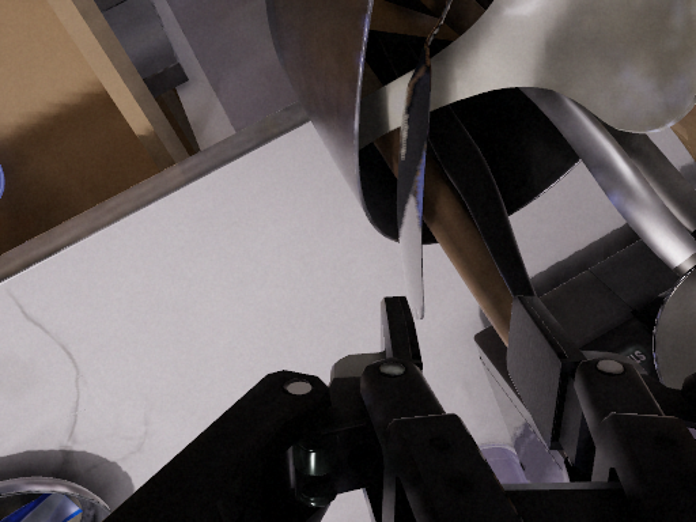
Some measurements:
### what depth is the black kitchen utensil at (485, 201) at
About 256mm

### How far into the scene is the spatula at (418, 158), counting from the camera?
About 205mm

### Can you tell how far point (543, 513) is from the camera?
About 91mm

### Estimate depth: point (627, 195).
About 226mm

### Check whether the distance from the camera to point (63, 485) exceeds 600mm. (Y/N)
N

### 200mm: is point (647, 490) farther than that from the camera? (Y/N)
N

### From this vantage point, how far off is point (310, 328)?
About 467mm

